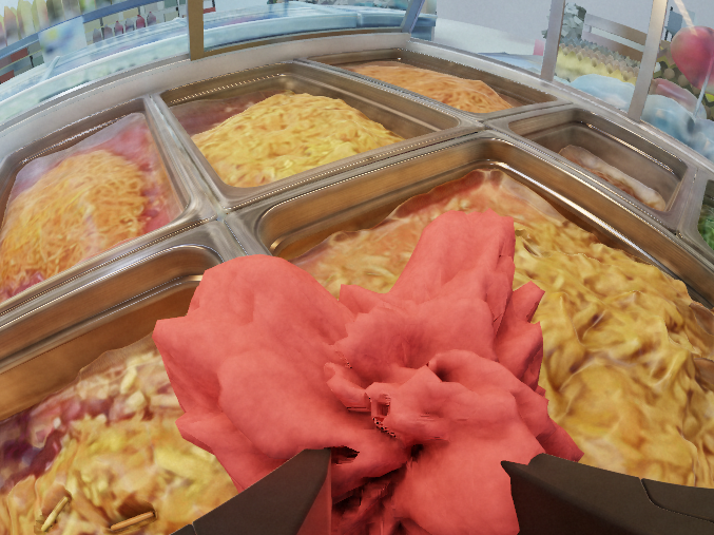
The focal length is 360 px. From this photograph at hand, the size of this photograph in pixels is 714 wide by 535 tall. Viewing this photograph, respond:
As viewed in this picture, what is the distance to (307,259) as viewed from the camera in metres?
0.29

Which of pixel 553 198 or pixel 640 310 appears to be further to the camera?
pixel 553 198

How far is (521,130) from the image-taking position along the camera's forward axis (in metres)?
0.43

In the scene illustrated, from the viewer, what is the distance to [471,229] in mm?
100

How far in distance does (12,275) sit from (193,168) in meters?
0.28

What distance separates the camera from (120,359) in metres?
0.22

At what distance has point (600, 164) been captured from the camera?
1.699ft

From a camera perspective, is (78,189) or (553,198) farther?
(78,189)

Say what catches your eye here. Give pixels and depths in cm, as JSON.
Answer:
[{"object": "red cloth", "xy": [286, 349], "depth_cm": 6.8}]

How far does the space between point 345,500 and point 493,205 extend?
35.1cm

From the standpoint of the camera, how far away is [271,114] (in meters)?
0.51

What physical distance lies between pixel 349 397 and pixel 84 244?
15.32 inches

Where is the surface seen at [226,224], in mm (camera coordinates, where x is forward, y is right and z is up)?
(239, -93, 30)

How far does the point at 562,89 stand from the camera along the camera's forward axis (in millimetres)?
557

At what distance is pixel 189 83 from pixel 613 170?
818 mm

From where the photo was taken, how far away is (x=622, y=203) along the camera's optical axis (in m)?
0.27

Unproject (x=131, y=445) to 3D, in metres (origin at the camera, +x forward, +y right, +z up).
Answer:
(0.175, -0.142, -0.115)

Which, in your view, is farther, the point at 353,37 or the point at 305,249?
the point at 353,37
